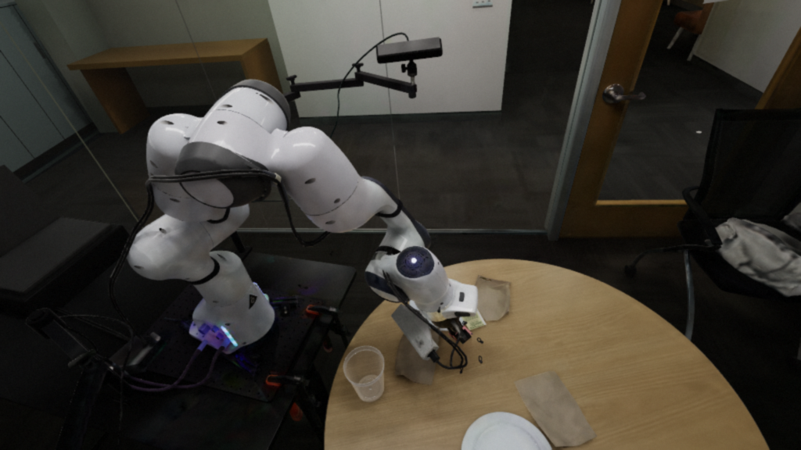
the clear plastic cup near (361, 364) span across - 8.8 centimetres.
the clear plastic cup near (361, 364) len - 12.6 centimetres.
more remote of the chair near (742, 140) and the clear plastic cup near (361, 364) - The chair.
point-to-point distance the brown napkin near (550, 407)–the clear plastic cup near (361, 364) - 43.6 centimetres.
